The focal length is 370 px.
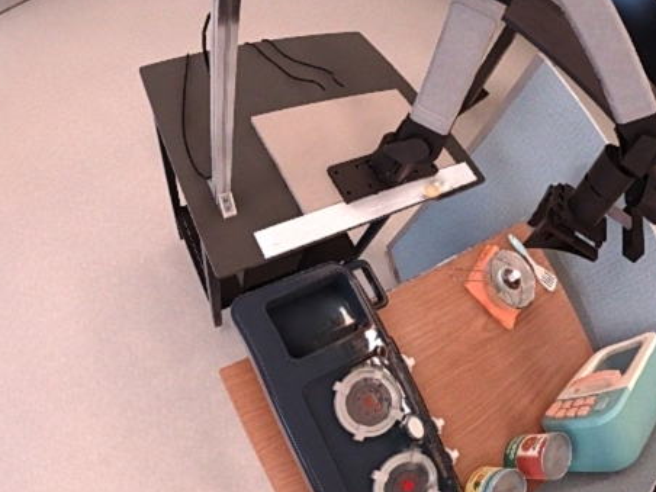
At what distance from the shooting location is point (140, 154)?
1.319 meters

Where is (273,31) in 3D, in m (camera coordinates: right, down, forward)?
(-0.282, -1.252, 1.890)

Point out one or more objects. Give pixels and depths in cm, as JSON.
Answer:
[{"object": "tomato sauce can", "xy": [544, 457], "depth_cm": 37.7}, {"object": "round silver cookware", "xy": [491, 283], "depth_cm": 51.9}, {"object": "dark toy stove", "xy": [324, 353], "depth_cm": 40.2}, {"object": "teal toy microwave", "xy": [620, 423], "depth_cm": 34.2}]

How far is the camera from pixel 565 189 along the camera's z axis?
46.2 cm

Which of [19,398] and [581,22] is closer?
[581,22]

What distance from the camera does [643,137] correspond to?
0.952ft

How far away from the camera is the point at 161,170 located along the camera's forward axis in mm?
1311

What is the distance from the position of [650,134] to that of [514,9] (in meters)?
1.387

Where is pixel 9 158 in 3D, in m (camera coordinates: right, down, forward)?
(-1.372, -0.396, 1.153)

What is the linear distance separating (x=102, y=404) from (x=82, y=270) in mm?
464

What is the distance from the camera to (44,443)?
0.787m

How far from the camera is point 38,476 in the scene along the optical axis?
73.1 centimetres

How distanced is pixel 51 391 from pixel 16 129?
1221mm

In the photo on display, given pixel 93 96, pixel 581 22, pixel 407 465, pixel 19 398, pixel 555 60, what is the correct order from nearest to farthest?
pixel 581 22
pixel 407 465
pixel 19 398
pixel 555 60
pixel 93 96

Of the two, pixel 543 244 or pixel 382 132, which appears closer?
pixel 543 244

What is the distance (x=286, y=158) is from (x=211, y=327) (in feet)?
2.432

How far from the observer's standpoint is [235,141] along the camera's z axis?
0.565 meters

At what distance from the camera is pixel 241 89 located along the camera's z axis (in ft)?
2.044
